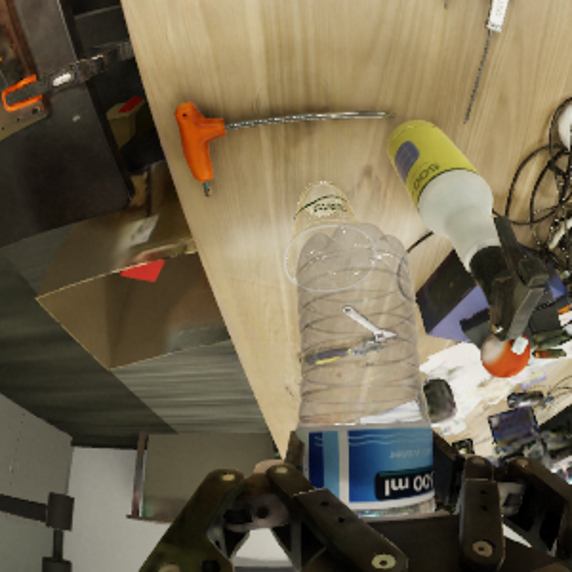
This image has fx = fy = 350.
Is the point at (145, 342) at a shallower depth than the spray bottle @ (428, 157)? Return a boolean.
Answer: false
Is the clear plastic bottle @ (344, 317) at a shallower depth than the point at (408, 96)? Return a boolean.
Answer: true
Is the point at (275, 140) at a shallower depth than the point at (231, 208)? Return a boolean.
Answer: true
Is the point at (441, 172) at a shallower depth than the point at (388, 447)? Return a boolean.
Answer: false
